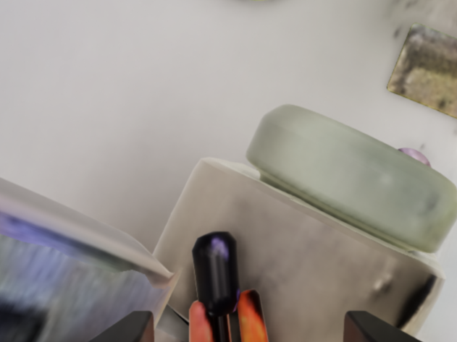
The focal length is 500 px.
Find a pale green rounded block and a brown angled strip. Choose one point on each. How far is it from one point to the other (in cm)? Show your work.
Pale green rounded block: pixel (285, 137), depth ~ 16.3 cm
Brown angled strip: pixel (453, 74), depth ~ 33.4 cm
Offset in the image plane ~ 14.4 cm
Depth offset = 33.4 - 16.3 = 17.1 cm
Total distance = sqrt(offset in the image plane**2 + depth offset**2) = sqrt(14.4**2 + 17.1**2) = 22.4 cm
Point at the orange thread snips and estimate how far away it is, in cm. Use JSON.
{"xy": [211, 308], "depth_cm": 13.1}
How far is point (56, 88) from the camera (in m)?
0.383
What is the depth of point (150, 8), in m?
0.374
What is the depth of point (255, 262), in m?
0.138
